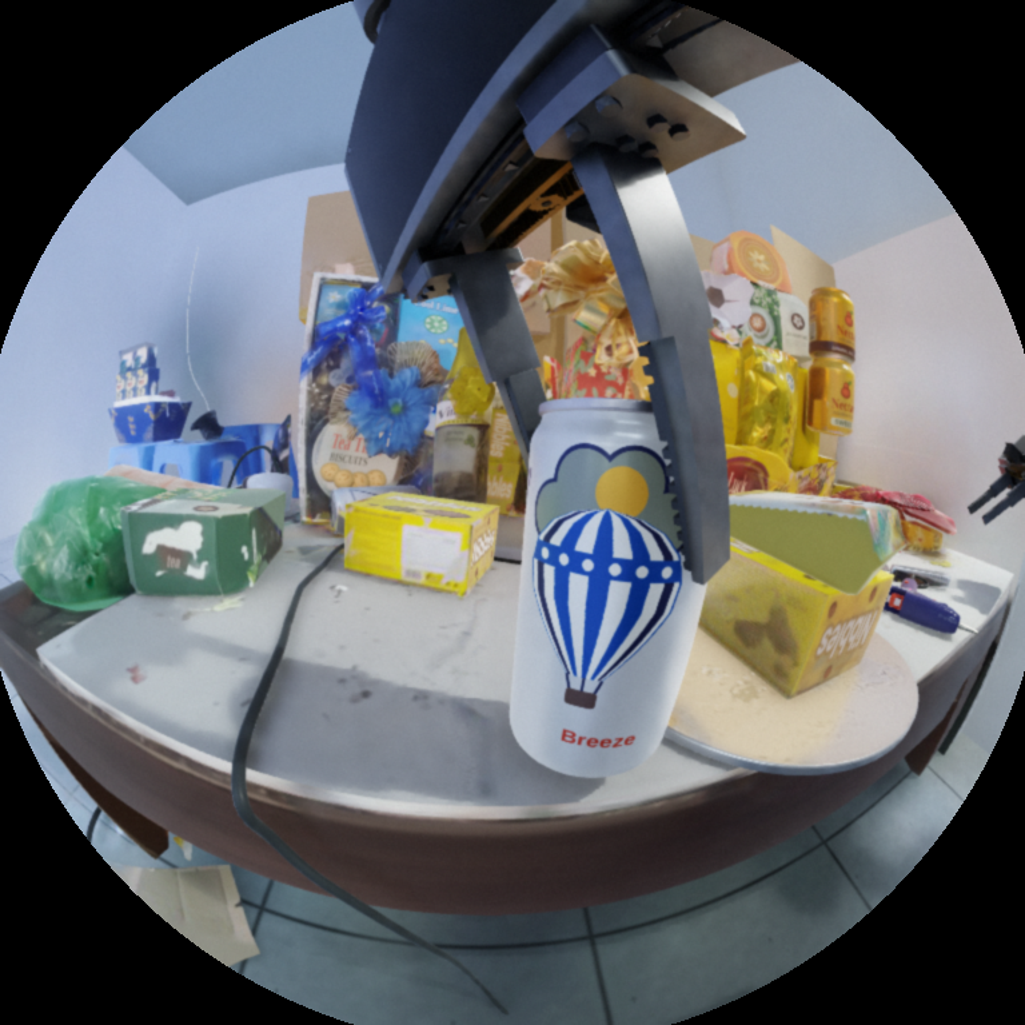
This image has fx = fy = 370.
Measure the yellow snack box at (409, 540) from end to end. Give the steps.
Physical size ≈ 13.5 cm
Endpoints: (344, 532), (493, 552)
Apparent size = √((493 − 344)² + (552 − 532)²) = 150 px
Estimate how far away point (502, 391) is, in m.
0.12
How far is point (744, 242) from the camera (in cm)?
34.4
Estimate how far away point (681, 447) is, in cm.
6.7
